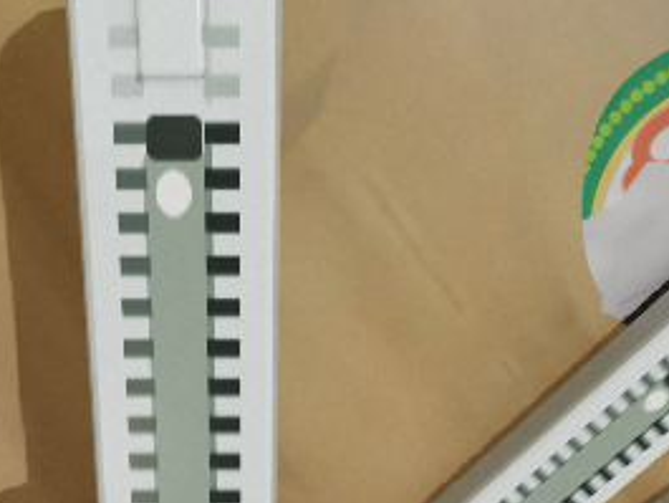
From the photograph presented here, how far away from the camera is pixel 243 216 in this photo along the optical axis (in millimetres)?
72

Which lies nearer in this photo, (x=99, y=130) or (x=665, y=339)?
(x=99, y=130)

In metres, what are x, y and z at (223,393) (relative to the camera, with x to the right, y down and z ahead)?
(-0.013, 0.017, 0.075)

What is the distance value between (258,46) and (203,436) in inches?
1.74

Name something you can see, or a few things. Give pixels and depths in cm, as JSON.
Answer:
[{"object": "white utility knife", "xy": [175, 188], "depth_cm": 7.1}]

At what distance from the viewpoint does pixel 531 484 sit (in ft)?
0.46

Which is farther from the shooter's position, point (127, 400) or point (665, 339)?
point (665, 339)

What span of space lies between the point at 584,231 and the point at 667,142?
0.075ft

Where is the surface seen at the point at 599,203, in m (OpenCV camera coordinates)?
(0.053, -0.009, 0.144)

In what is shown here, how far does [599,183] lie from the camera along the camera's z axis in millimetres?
143

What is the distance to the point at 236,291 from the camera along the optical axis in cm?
7.3

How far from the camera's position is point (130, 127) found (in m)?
0.07

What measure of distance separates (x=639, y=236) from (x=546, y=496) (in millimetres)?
58

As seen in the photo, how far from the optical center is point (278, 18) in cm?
7.1

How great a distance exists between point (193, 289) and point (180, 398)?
0.044 ft

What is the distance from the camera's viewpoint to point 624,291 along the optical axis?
14.8 centimetres

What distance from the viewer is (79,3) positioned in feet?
0.22
